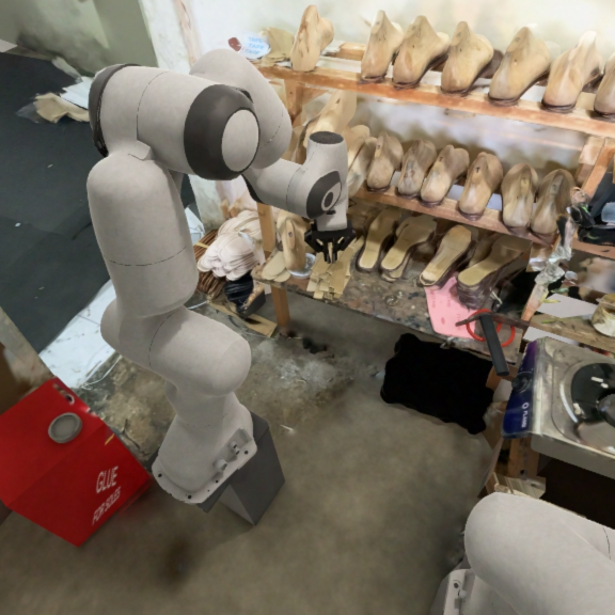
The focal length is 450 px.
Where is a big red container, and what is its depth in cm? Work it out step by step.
Pixel: (87, 478)
Opposite edges: (8, 409), (104, 522)
Size in pixels = sqrt((104 - 8)**2 + (522 - 409)**2) = 148 px
Actual size ~ 39.5 cm
Depth = focal length * actual size / size in pixels = 450 * 39.5 / 148 = 120.1 cm
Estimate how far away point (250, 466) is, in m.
1.005
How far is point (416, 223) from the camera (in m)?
1.305
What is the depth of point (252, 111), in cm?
50.9
